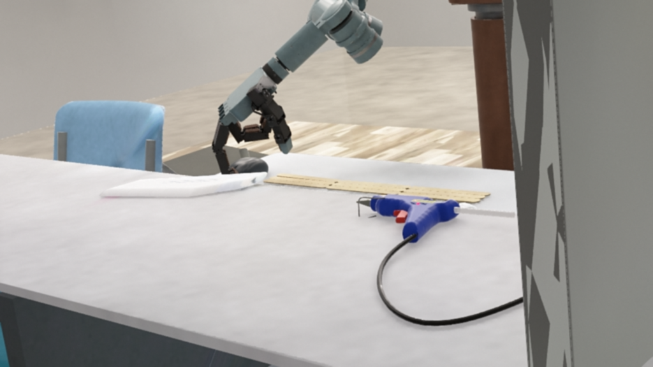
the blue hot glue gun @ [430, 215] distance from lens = 1.17 m
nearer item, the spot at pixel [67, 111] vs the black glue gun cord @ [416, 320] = The black glue gun cord @ [416, 320]
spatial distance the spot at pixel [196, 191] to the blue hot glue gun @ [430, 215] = 0.40 m
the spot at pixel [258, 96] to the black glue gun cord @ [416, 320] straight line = 0.93 m
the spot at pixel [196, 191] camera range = 1.45 m
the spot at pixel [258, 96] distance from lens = 1.79 m
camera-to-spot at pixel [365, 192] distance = 1.77 m
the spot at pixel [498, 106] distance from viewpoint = 2.02 m
